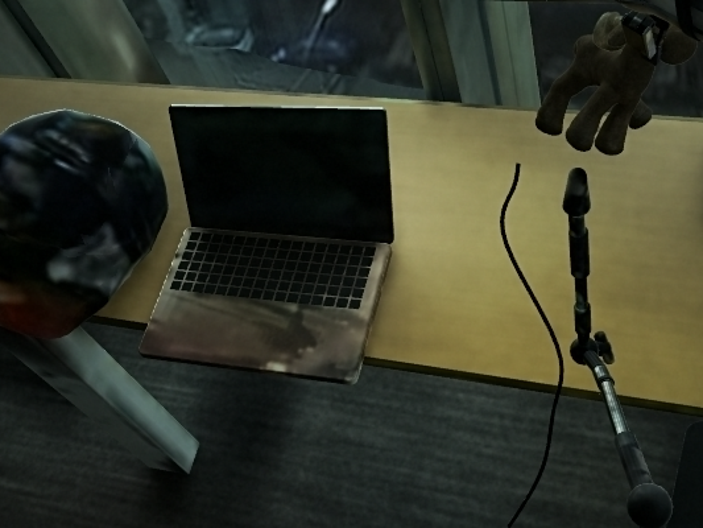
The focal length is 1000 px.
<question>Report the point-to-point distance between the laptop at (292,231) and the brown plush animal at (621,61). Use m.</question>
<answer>0.57 m</answer>
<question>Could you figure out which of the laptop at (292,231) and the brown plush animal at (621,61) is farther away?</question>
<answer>the laptop</answer>
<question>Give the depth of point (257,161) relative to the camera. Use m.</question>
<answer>1.46 m</answer>
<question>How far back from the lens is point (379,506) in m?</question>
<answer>2.05 m</answer>
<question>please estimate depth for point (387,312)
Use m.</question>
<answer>1.41 m</answer>
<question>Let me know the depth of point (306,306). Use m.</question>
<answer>1.43 m</answer>
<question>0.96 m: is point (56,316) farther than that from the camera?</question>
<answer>yes</answer>
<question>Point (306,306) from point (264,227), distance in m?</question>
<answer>0.16 m</answer>
